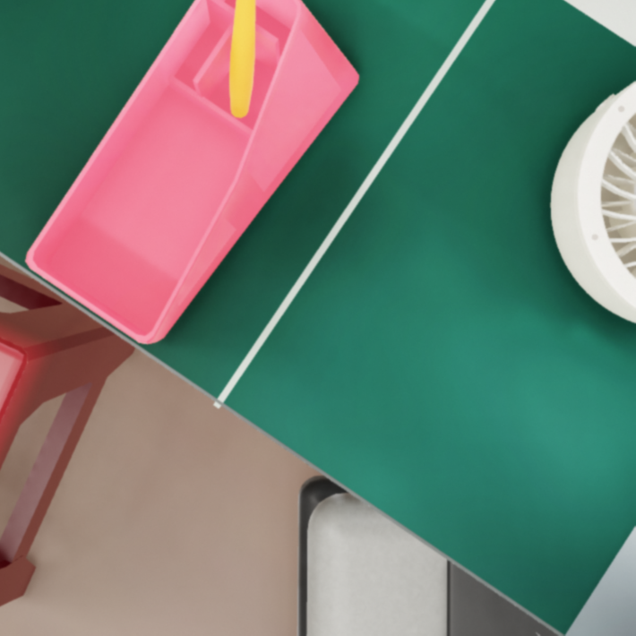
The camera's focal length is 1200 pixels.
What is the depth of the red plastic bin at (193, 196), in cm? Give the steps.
Real span ≈ 20.6 cm
Edges: (93, 310), (302, 2)
Span in the image = √((302 - 93)² + (310 - 2)²) = 372 px
Distance = focal length × real span / span in the image = 1200 × 20.6 / 372 = 66.5 cm
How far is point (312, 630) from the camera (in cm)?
124.7
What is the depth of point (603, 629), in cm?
66.9
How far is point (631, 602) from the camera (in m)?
0.669
